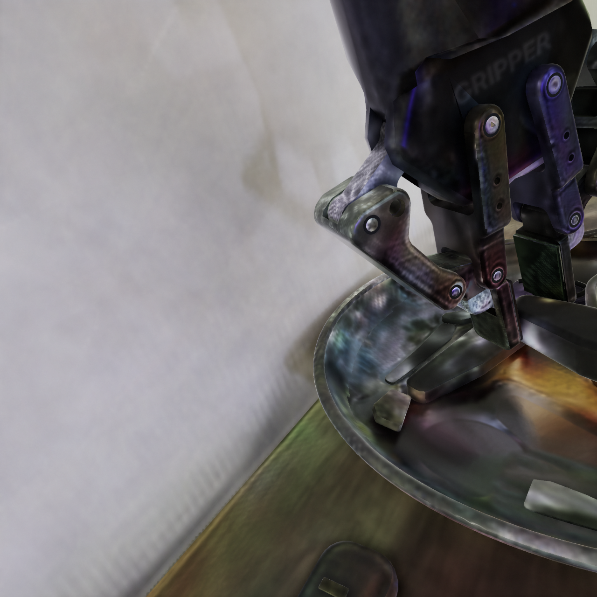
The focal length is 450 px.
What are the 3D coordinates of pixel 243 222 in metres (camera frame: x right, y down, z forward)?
(-0.031, -0.043, 0.253)

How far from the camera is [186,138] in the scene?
0.219 meters

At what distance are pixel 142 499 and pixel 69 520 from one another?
0.034 meters

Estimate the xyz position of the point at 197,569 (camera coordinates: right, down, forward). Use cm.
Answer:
(-4.9, 13.3, 22.1)

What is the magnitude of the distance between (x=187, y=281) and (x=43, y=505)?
0.112 metres

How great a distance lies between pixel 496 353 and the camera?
0.278 meters

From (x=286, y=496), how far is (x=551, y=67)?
0.227 m

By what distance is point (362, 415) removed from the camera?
248mm

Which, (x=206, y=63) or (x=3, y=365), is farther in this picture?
(x=206, y=63)

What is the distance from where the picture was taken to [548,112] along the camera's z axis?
143 mm

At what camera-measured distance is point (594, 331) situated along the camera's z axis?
164mm

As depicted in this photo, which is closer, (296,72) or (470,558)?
(470,558)

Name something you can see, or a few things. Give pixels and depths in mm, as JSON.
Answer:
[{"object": "small pale grey slab", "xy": [572, 511], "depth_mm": 181}, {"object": "eraser", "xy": [387, 410], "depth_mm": 245}]

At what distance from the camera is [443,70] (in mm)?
129

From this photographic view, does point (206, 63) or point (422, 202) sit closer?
point (206, 63)

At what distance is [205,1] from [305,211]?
12.7cm

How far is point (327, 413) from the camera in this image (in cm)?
22.0

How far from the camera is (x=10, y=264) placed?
163mm
